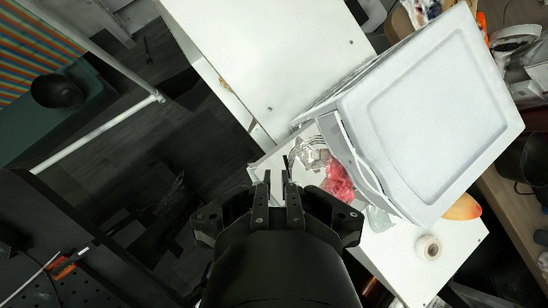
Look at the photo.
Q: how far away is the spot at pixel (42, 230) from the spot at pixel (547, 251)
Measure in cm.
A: ~146.1 centimetres
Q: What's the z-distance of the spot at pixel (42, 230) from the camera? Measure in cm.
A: 30.7 centimetres.
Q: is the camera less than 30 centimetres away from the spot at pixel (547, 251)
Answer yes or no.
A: no
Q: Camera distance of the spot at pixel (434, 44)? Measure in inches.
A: 7.2 inches, roughly.
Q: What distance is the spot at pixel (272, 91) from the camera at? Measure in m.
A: The spot at pixel (272, 91) sits about 0.326 metres away.
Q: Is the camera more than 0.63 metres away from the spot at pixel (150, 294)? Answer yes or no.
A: no
